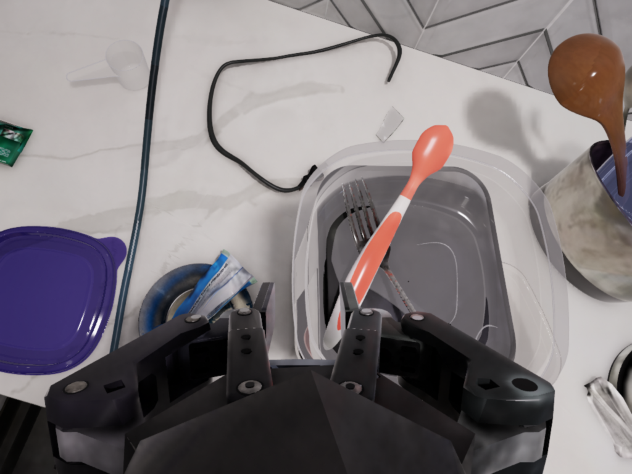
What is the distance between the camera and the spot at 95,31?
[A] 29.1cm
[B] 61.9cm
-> B
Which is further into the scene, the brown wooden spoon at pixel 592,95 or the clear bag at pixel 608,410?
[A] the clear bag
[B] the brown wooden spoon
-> A
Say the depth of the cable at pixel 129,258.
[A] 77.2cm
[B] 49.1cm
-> B
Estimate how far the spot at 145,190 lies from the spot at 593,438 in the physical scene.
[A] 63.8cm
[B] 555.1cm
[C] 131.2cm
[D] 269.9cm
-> A
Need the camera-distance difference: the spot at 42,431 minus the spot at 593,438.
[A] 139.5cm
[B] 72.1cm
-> B
